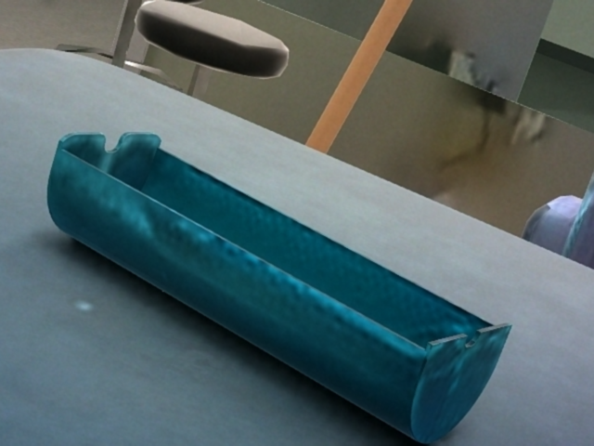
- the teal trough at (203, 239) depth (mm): 509
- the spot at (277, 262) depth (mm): 558
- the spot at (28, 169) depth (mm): 639
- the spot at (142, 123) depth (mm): 780
